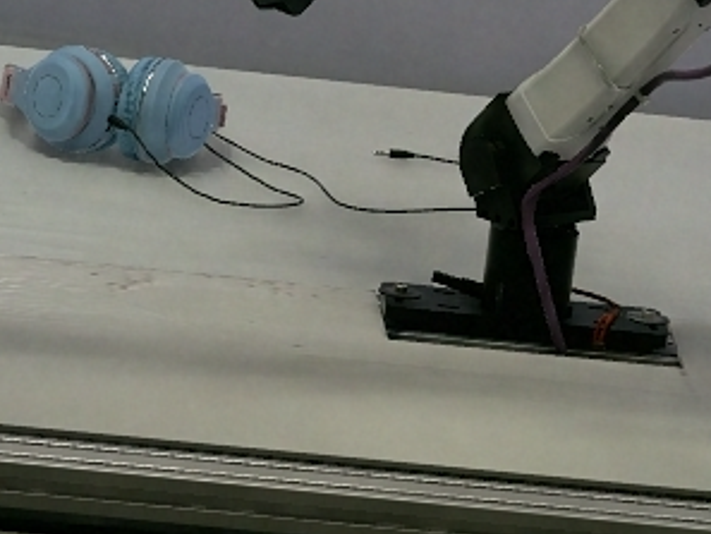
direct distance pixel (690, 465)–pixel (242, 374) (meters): 0.3
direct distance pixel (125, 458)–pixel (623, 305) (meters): 0.6
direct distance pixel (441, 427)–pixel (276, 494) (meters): 0.2
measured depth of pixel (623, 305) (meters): 4.1
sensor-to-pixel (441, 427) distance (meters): 3.7
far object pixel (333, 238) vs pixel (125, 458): pixel (333, 238)
